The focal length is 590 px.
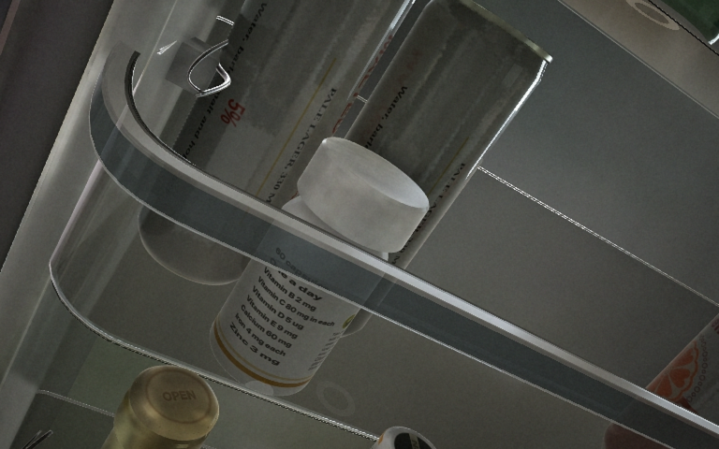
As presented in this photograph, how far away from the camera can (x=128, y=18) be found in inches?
6.95

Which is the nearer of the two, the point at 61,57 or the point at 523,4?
the point at 61,57

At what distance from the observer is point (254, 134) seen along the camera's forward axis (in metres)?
0.220

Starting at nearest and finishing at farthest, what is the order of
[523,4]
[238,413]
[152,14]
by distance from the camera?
[152,14] < [523,4] < [238,413]

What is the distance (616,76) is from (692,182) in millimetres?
83

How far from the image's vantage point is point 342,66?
0.705 ft

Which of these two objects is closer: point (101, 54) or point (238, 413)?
point (101, 54)

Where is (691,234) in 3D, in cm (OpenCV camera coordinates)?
(19.4, 0.6, 34.2)

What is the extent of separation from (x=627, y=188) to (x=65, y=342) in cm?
32.3

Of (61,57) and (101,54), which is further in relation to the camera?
(61,57)

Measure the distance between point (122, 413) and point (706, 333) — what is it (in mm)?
274

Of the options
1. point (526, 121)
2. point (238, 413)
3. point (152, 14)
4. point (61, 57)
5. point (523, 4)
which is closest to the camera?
point (152, 14)

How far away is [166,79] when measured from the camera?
0.219 metres

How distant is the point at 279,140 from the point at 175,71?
46 millimetres

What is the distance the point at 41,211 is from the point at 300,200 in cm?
8.8

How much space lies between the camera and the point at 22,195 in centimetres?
23.8

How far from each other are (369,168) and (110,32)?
9.1cm

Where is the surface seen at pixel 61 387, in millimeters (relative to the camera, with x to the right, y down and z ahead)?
(-175, 96, 344)

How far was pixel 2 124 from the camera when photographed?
0.738ft

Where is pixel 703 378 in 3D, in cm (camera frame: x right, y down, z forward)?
(16.6, 7.4, 28.3)

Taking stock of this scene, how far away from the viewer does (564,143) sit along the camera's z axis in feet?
1.010

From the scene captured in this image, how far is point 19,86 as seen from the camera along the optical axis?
21.9 centimetres

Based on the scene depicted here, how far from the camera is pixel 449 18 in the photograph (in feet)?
0.718
